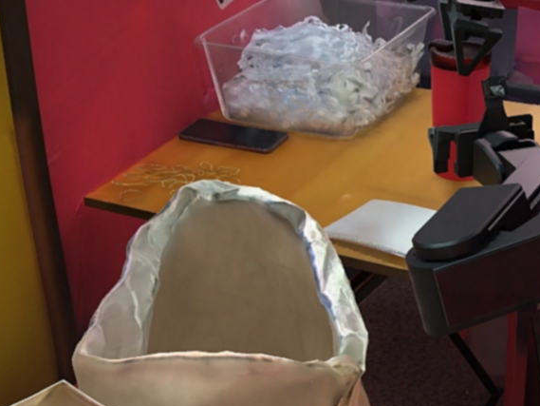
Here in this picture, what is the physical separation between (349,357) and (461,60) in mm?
599

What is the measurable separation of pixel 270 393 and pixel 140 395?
0.124 metres

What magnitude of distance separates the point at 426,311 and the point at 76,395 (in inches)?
15.55

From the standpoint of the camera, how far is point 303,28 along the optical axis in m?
1.943

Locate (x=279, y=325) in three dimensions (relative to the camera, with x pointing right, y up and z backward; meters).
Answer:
(0.012, -0.157, -1.520)

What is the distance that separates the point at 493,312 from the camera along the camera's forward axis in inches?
49.63

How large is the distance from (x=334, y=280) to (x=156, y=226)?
0.814 ft

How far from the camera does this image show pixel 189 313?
1.545m

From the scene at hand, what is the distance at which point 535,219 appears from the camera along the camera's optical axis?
1284 millimetres

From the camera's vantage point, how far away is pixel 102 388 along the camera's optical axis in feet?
3.741

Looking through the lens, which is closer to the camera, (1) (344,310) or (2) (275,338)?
(1) (344,310)

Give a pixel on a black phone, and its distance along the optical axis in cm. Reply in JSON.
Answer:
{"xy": [270, 137], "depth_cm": 185.2}

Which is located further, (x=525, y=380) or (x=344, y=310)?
(x=525, y=380)

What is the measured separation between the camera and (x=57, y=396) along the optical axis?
110.6 centimetres

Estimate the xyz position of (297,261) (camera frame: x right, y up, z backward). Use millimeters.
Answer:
(32, -69, -1392)

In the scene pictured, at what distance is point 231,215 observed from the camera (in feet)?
4.734

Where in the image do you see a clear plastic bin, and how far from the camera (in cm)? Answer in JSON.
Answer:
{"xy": [313, 107], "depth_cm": 183.4}

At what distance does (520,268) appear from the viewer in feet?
4.089

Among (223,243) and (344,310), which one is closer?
(344,310)
